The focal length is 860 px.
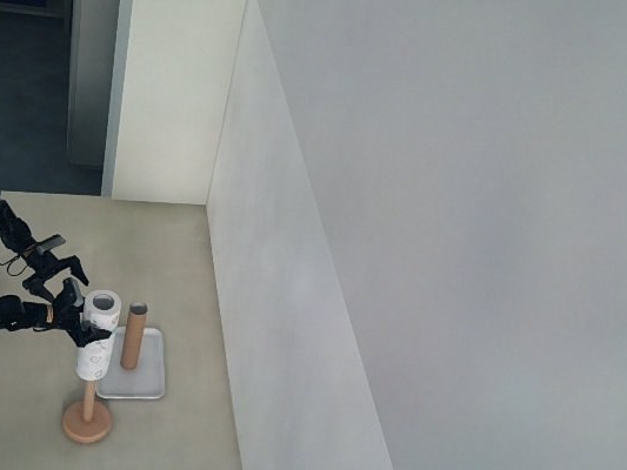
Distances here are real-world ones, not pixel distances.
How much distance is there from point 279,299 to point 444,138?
0.91m

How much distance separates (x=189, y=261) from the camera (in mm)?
2897

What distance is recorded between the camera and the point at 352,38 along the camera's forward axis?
1654mm

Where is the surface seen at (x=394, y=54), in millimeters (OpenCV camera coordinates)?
(136, -303, 1445)

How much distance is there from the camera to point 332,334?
169.2 cm

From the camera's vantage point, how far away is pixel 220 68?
2745 mm

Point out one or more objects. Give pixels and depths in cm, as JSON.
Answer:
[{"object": "wooden paper towel holder", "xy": [95, 420], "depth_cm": 233.7}, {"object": "white paper towel roll", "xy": [104, 310], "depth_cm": 201.2}, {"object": "empty brown cardboard tube", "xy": [139, 322], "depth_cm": 236.9}]

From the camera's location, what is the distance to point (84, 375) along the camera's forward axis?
7.031 feet

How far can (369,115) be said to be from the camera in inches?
60.84

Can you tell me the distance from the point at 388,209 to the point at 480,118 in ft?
1.08

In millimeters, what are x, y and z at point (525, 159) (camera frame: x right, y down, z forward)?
(255, -91, 1035)

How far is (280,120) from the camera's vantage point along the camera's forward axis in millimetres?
2142

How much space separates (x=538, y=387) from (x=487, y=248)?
0.672 ft

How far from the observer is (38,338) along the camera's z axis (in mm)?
2518

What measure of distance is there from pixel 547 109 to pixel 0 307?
1.36 metres

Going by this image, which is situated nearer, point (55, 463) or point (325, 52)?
point (325, 52)

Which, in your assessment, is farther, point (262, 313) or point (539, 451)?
point (262, 313)

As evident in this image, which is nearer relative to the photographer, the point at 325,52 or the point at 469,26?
the point at 469,26
